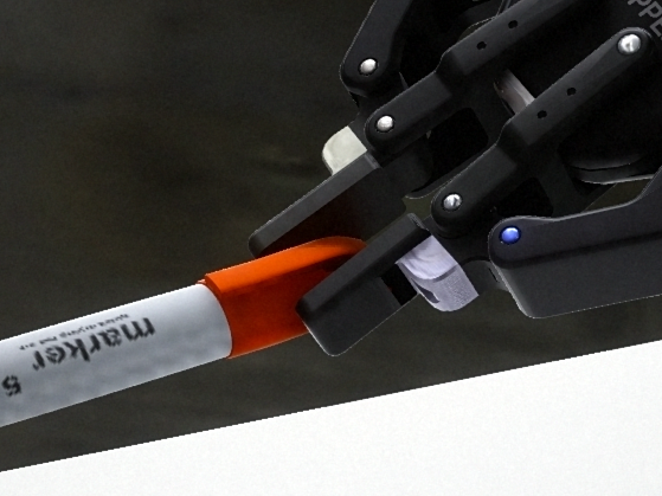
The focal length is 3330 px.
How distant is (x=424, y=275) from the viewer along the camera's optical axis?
2.620 feet

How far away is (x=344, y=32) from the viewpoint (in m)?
2.144

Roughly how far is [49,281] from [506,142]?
1138 millimetres

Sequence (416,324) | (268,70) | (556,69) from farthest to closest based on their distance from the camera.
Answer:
(268,70) → (416,324) → (556,69)

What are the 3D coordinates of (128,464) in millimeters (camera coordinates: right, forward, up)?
(-57, 940, -61)

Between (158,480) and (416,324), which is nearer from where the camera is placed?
(158,480)

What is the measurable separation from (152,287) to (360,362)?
13.0cm

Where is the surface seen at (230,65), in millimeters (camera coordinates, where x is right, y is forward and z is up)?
(-64, 2100, 115)

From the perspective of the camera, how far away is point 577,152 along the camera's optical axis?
0.803 m

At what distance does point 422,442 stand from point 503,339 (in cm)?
97.6

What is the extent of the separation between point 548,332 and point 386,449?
0.994 meters

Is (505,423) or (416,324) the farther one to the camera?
(416,324)

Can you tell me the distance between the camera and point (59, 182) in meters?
1.988

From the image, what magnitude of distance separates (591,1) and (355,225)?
0.081 meters

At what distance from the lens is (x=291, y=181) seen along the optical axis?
202.0cm

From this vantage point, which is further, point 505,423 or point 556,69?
point 505,423

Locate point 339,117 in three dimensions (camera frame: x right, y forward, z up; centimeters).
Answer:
(0.5, 207.5, 8.1)

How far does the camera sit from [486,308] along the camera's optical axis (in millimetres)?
1956

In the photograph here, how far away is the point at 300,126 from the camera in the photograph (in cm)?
206.3

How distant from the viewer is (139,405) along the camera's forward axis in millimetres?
1851

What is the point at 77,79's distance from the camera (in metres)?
2.067

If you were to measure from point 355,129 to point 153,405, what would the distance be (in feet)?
3.400

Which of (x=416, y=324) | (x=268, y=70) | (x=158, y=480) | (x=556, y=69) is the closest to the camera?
(x=556, y=69)
